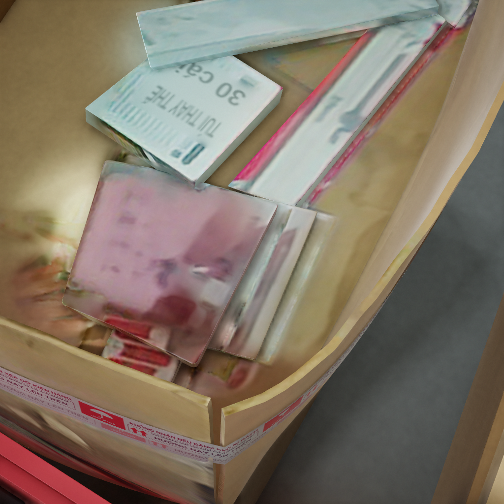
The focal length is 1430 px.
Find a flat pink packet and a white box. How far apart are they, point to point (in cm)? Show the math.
Flat pink packet: pixel (180, 290), depth ~ 158.2 cm
White box: pixel (188, 118), depth ~ 164.0 cm
Gap across the image ~ 19.5 cm
Depth gap = 164.0 - 158.2 = 5.8 cm
Distance = sqrt(gap across the image**2 + depth gap**2) = sqrt(19.5**2 + 5.8**2) = 20.3 cm
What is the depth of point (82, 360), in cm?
117.5
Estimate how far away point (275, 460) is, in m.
2.100
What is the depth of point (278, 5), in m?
1.700
